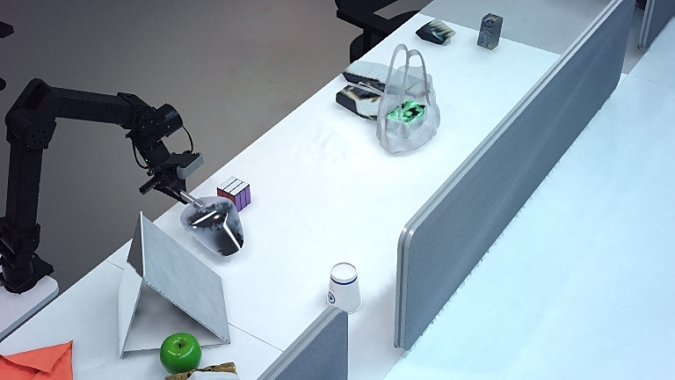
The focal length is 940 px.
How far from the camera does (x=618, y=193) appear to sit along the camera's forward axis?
2249mm

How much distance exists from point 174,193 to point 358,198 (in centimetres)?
43.7

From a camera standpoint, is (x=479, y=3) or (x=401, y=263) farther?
(x=479, y=3)

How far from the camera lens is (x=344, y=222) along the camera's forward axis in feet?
7.12

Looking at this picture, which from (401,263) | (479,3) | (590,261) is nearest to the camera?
(401,263)

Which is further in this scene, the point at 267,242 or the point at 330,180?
the point at 330,180

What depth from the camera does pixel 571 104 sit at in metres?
2.24

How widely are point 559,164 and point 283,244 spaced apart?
2.428ft

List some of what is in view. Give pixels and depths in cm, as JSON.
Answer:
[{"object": "green apple", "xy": [180, 358], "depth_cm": 175.8}, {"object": "metal scoop", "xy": [221, 235], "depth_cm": 209.1}, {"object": "translucent plastic bag", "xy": [402, 83], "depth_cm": 233.8}, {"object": "paper cup", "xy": [345, 277], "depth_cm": 190.4}, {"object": "grey folded board", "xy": [199, 303], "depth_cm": 186.0}]

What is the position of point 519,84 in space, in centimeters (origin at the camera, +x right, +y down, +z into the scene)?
(51.5, -29.9, 264.1)

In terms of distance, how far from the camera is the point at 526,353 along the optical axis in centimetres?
185.2

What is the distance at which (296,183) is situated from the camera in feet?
7.51

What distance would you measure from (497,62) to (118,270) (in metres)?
1.29

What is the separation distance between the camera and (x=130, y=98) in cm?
201.5

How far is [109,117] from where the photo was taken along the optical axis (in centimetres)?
195.0

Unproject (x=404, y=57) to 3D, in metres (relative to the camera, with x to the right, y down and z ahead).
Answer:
(0.199, -0.391, 2.762)

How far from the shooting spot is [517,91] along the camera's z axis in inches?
102.71

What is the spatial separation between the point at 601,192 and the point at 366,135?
61.3 centimetres
